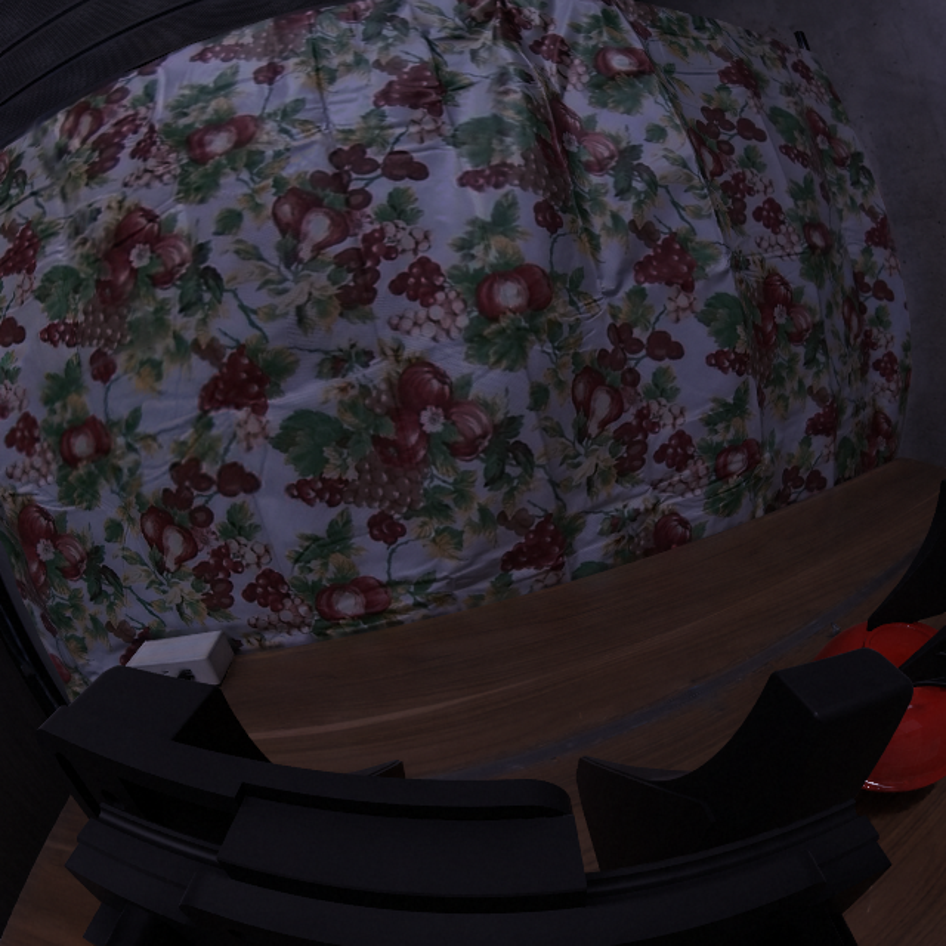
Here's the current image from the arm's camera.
jaw tips to pixel [664, 745] forward along the gripper's axis - 14.8 cm
end effector to pixel [327, 751] axial - 19.1 cm
pixel [664, 745] sideways correction - right: 14.9 cm
fingertips to pixel [495, 643] - 38.7 cm
pixel [327, 751] L/R of the fingertips - left
